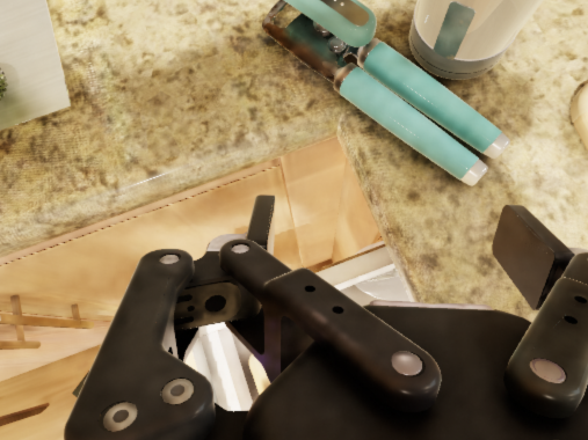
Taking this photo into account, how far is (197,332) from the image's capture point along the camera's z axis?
119 mm

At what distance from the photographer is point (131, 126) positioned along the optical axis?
12.96 inches

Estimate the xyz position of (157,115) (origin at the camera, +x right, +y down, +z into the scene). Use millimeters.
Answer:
(-110, -84, 331)

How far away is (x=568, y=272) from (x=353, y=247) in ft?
1.80

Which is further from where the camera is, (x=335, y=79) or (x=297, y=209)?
(x=297, y=209)

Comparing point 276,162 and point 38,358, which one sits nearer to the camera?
point 276,162

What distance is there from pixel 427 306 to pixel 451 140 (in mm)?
215

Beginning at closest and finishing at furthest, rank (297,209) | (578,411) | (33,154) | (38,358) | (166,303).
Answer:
1. (578,411)
2. (166,303)
3. (33,154)
4. (297,209)
5. (38,358)

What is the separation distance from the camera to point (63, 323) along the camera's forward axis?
57.9 cm

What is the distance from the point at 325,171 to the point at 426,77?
0.21 metres

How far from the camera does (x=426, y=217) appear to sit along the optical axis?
29.4 centimetres

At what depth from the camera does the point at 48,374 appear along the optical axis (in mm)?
1105

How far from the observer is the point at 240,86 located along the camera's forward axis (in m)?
0.33

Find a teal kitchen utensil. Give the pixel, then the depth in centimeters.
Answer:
(331, 36), 32.4 centimeters

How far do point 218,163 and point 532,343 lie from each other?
0.897 feet

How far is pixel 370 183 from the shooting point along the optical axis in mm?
309

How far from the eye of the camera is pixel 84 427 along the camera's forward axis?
0.218 ft

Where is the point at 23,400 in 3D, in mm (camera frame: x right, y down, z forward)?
(-717, 479, 1090)
